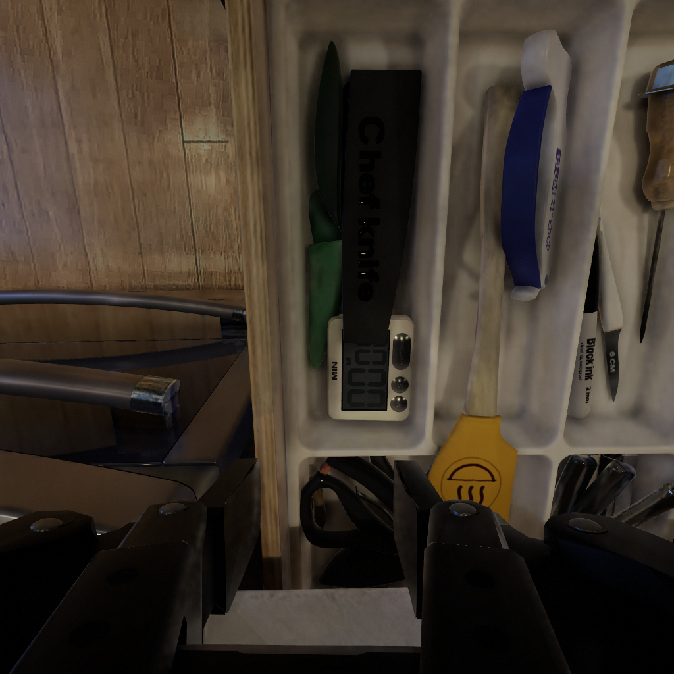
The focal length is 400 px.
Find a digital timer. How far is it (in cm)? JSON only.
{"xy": [374, 381], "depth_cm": 29.4}
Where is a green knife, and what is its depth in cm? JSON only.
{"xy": [330, 113], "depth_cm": 24.7}
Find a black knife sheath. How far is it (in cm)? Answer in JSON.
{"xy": [385, 108], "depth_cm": 25.3}
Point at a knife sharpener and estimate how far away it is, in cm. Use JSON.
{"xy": [528, 153], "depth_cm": 22.3}
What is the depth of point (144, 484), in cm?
20.2
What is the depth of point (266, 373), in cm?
22.0
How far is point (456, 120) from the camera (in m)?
0.263
